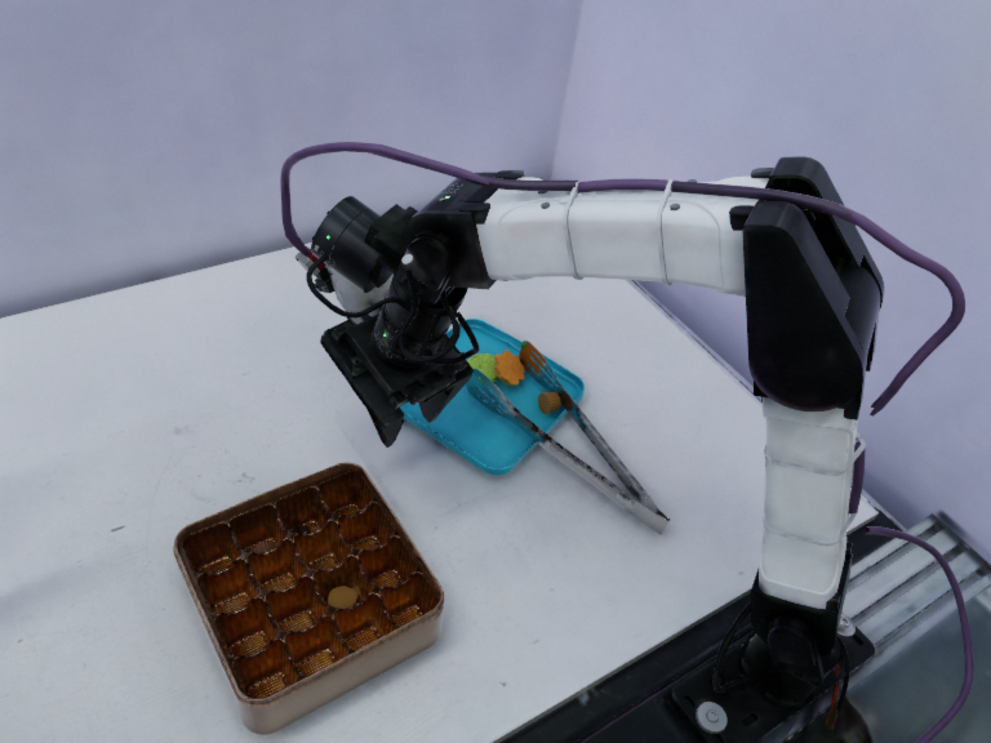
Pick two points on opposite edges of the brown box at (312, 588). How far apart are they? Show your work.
True size ≈ 19.8 cm
Opposite edges: (269, 490), (356, 687)
Apparent size = √((356 − 269)² + (687 − 490)²) = 215 px
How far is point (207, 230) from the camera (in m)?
1.04
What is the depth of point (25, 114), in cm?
83.8
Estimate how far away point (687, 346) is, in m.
1.06
